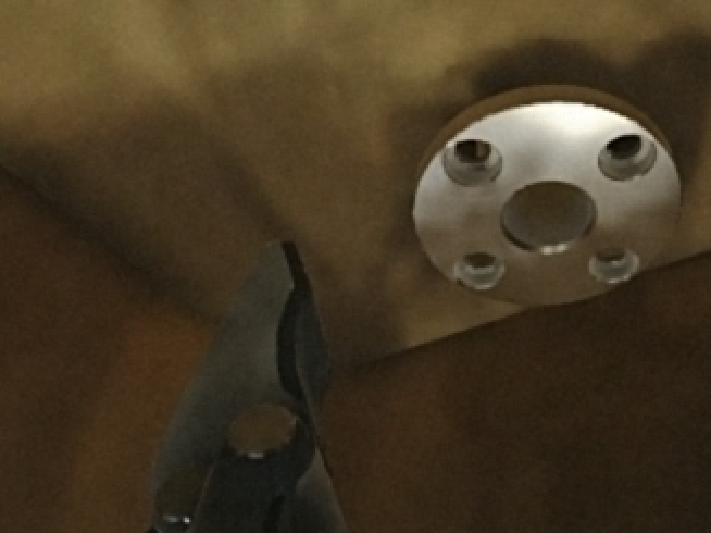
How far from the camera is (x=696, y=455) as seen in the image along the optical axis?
0.467 ft

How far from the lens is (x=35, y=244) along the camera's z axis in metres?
0.182

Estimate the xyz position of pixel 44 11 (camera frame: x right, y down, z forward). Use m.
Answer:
(-0.056, -0.048, 0.153)

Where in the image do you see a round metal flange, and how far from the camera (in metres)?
(533, 227), 0.150 metres

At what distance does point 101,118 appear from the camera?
170 millimetres

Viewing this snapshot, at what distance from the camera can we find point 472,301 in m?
0.200

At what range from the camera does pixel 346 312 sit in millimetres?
209

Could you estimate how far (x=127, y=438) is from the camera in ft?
0.597

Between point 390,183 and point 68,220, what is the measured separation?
78 millimetres

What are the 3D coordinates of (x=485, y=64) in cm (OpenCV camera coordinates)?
(2.8, -4.2, 14.6)

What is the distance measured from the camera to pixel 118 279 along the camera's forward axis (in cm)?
19.8

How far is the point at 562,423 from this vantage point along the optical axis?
16.9 cm
